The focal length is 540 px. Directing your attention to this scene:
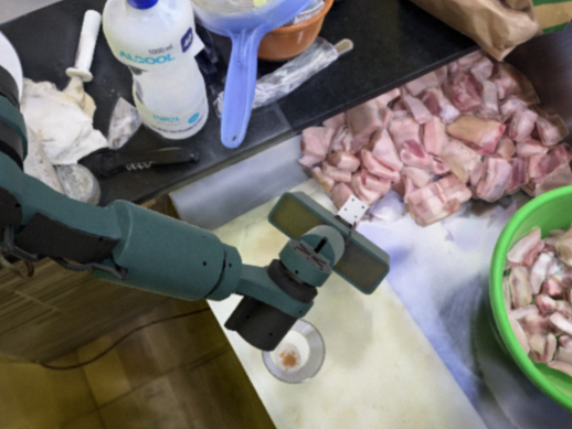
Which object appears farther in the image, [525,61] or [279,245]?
[525,61]

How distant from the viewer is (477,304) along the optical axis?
862 millimetres

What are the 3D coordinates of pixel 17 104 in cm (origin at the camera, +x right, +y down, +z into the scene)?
(-19.3, -7.9, 37.4)

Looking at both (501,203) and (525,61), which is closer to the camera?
(501,203)

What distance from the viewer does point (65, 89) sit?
69.8 cm

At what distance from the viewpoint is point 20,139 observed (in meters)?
0.352

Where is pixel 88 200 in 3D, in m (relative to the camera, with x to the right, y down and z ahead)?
(-0.239, -0.017, 0.638)

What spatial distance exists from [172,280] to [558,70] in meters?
0.907

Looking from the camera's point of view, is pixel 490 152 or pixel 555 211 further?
pixel 490 152

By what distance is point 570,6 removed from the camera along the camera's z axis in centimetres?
76.6

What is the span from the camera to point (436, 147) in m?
0.863

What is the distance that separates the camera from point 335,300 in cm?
83.9

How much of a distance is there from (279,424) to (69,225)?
54.5cm

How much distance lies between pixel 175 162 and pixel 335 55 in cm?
27.1

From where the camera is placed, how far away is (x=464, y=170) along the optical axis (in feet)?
2.884

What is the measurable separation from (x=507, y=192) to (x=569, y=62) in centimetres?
31.5

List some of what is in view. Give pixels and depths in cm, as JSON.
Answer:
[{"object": "plastic-wrapped utensil", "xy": [314, 61], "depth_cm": 73.2}, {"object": "translucent white plastic bottle", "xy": [161, 110], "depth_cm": 62.6}]

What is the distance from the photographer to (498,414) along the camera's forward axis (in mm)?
814
